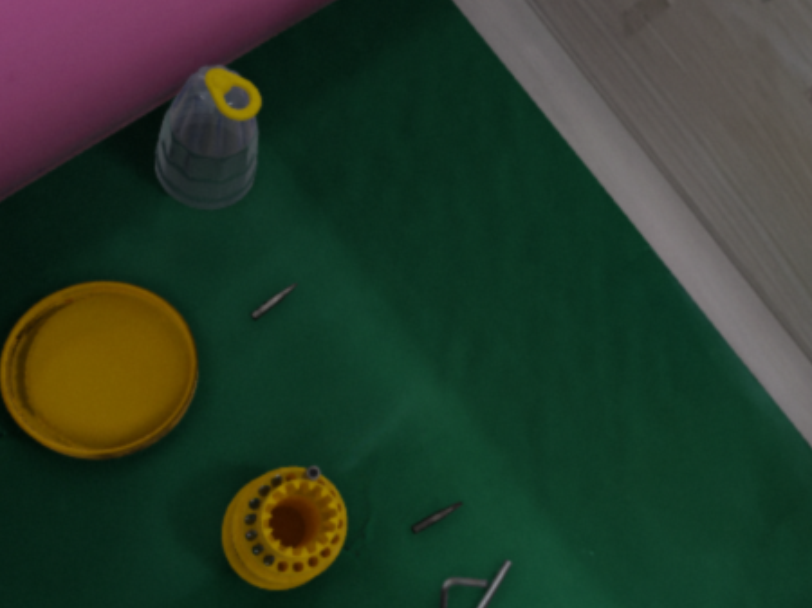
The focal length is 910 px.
1. Not the length, the width: how wide is the clear cover?
(A) 4.4 cm (B) 2.4 cm
A
2. Between the clear cover at pixel (x=221, y=157) and the yellow jar lid at pixel (x=71, y=377), what's the distance?
(A) 11.8 cm (B) 5.4 cm
A
3. How far back from the lens is the clear cover?
(A) 41.6 cm (B) 63.2 cm
A
4. What depth does the camera see the yellow jar lid at?
(A) 40.6 cm (B) 28.5 cm
A
